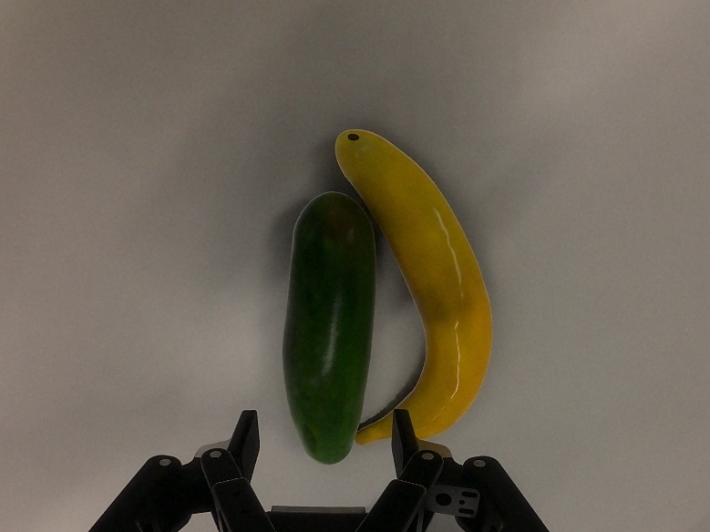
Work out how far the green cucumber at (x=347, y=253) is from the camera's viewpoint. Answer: Roughly 20.9 cm from the viewpoint.
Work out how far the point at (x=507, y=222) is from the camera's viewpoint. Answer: Roughly 24.3 cm from the viewpoint.
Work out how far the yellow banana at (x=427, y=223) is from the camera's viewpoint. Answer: Roughly 20.8 cm from the viewpoint.
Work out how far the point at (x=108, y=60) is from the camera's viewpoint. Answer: Roughly 20.5 cm from the viewpoint.
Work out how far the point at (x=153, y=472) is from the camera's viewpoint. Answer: Roughly 13.7 cm from the viewpoint.
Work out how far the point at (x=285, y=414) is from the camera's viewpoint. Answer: Roughly 28.2 cm from the viewpoint.
